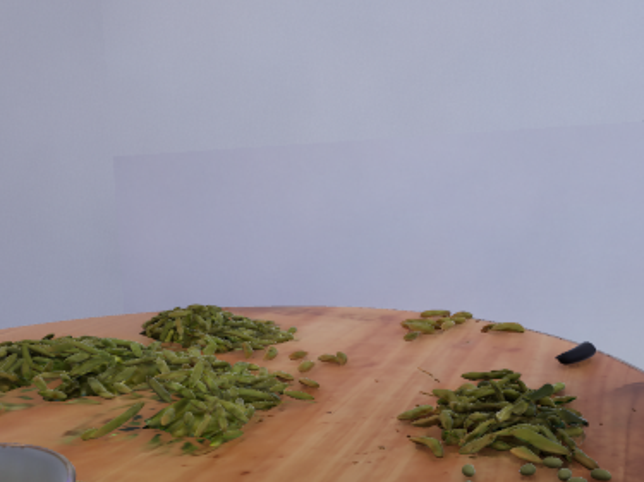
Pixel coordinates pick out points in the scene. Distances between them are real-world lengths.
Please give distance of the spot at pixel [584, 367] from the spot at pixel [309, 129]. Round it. 1.0 m.
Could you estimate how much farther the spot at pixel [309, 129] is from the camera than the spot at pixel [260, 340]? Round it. 0.7 m.
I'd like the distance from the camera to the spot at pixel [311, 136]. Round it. 1.7 m.
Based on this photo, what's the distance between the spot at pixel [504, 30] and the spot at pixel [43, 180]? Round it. 1.2 m.
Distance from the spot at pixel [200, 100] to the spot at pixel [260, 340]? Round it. 0.9 m.
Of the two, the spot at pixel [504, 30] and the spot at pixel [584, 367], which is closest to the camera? The spot at pixel [584, 367].
